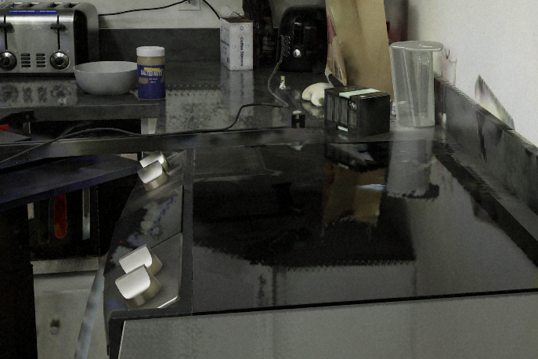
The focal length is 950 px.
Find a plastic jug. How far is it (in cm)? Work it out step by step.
Pixel: (420, 114)
Opposite edges: (393, 87), (433, 85)
Span in the image = sqrt((433 - 393)^2 + (87 - 85)^2) = 40 px
Actual span: about 9.4 cm
Depth = focal length * actual span / span in the image = 950 * 9.4 / 40 = 223.2 cm
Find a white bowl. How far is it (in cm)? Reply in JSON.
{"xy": [102, 71], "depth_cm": 252.7}
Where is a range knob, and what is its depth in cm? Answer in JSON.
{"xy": [153, 173], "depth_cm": 173.0}
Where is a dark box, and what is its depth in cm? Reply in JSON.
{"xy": [359, 101], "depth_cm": 203.3}
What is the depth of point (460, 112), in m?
2.017
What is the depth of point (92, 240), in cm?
250.8
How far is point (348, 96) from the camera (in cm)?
206.1
